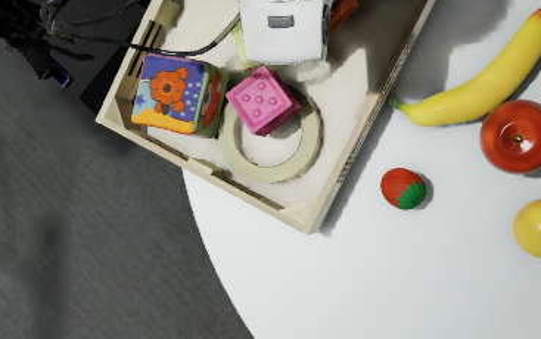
Tell me the distance from the viewpoint to the large red apple located at column 521, row 137.
A) 17.4 cm
B) 141.8 cm
C) 35.0 cm
D) 70.4 cm
D
How far are the pink block located at column 264, row 111 and the large red apple located at column 521, row 137 from each other?
A) 68.8 cm
B) 24.9 cm
C) 114.3 cm
D) 41.4 cm
B
Check: the pink block located at column 264, row 111 nearer than 44 cm to camera?
A) No
B) Yes
A
